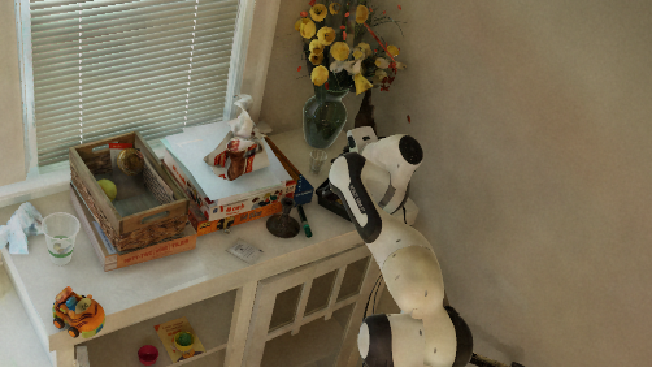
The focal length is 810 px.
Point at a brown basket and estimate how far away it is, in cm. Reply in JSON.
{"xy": [166, 207], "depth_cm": 194.2}
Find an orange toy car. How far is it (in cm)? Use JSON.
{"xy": [90, 323], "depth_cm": 182.0}
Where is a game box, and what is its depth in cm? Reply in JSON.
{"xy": [103, 244], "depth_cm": 199.8}
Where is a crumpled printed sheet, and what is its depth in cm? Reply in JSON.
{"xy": [229, 159], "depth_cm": 217.9}
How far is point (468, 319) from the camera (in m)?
2.29
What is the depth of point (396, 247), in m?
1.56
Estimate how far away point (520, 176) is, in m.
1.98
